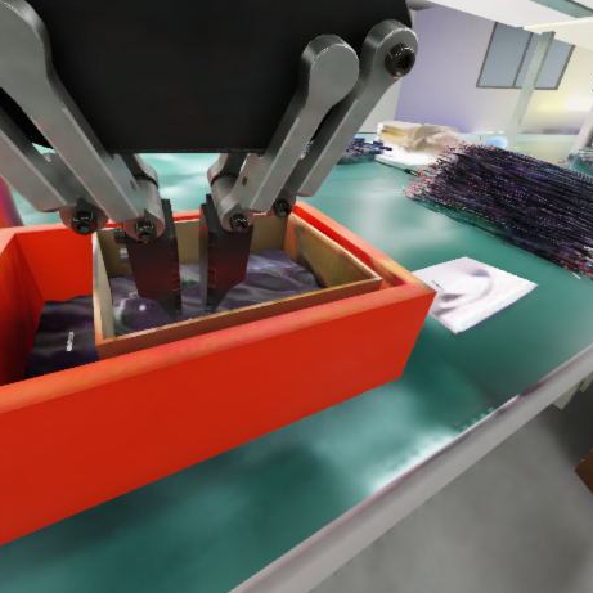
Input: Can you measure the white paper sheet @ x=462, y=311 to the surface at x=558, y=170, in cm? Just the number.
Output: 32.7
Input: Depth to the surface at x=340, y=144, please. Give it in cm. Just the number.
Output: 7.0
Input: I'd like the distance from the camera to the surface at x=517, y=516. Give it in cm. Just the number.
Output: 86.0
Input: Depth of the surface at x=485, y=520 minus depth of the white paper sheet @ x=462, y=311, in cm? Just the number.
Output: 62.2
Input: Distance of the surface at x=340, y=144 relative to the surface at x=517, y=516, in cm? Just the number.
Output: 109.9
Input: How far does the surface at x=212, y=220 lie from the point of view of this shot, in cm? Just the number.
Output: 9.6
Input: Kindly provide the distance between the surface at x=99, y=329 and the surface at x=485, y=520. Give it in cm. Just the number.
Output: 103.7
